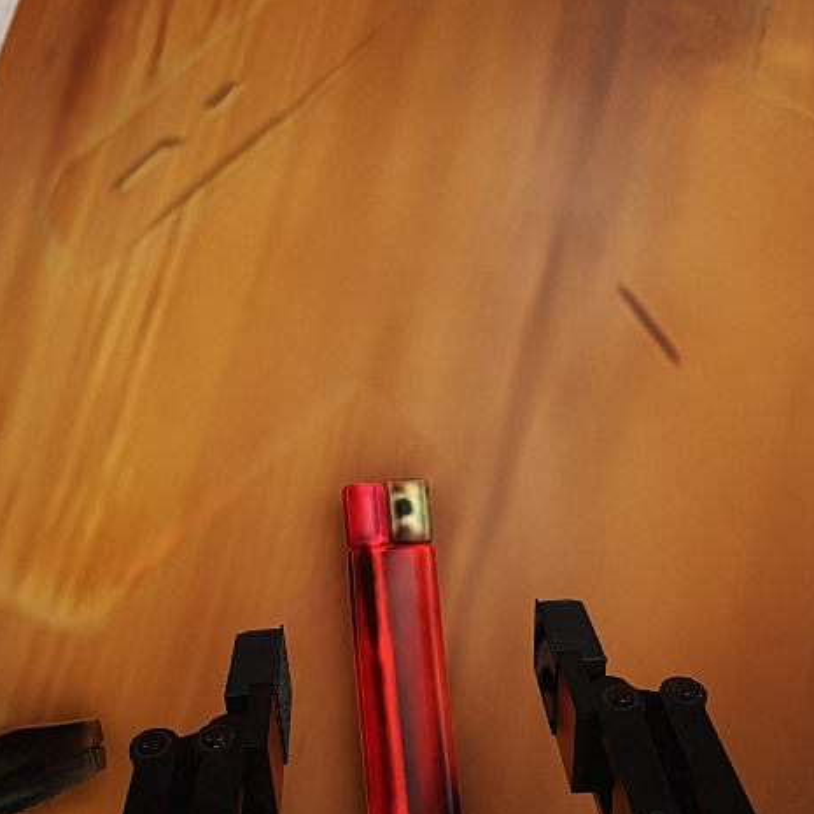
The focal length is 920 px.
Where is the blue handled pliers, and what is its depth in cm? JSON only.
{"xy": [6, 762], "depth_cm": 20.3}
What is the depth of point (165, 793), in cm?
13.5
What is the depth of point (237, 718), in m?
0.148
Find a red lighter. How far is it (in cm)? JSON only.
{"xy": [389, 676], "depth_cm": 20.7}
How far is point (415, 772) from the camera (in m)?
0.204
